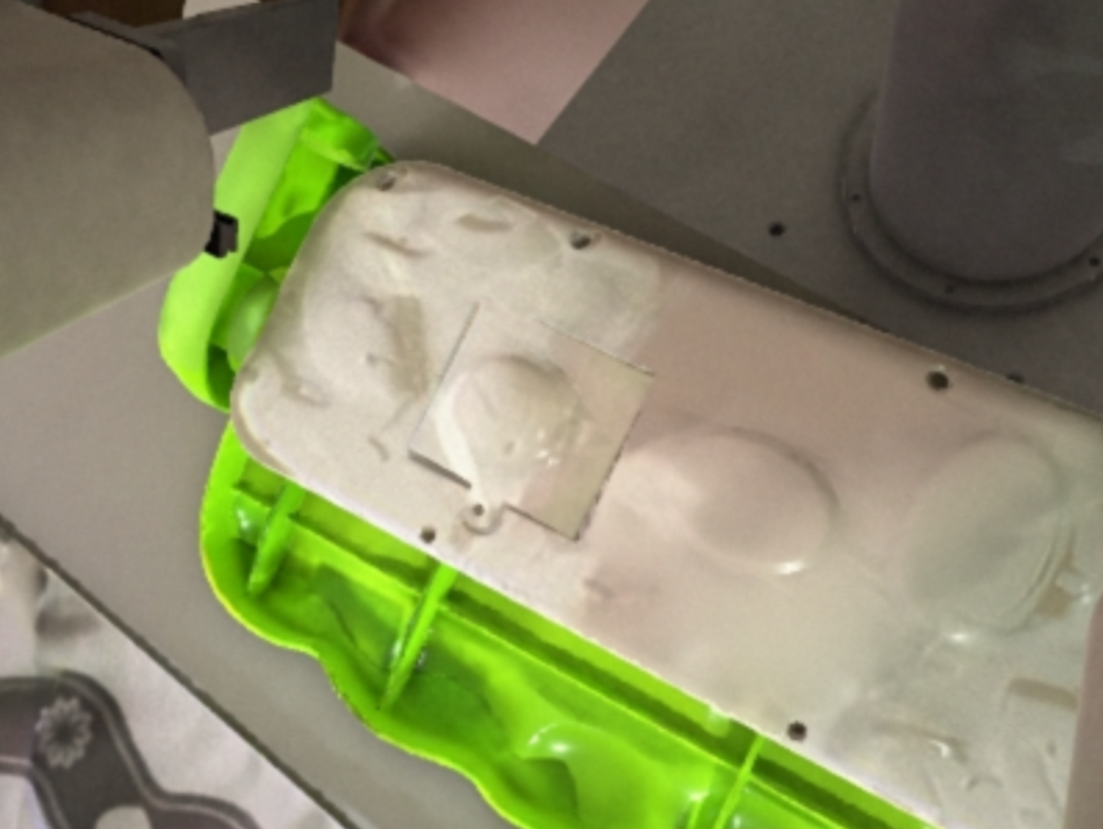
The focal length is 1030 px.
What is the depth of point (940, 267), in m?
0.688
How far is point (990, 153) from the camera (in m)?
0.515
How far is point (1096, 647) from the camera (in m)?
0.127
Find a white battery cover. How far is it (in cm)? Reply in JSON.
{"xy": [530, 444], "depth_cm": 28.0}
